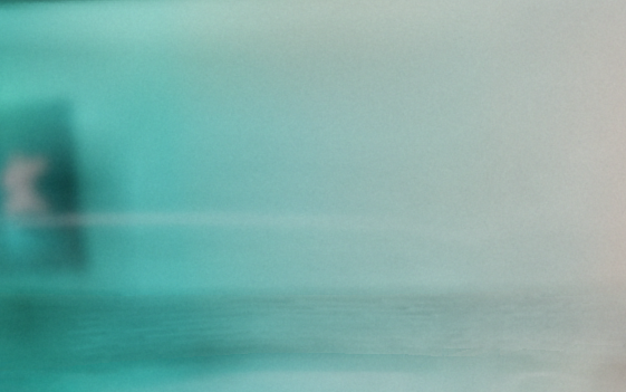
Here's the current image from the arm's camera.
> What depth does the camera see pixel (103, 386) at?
Pixel (103, 386) sits about 138mm away.
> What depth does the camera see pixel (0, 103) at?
Pixel (0, 103) sits about 119mm away.
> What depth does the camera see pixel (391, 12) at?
Pixel (391, 12) sits about 119mm away.
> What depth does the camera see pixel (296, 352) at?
Pixel (296, 352) sits about 138mm away.
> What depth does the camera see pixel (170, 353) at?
Pixel (170, 353) sits about 137mm away.
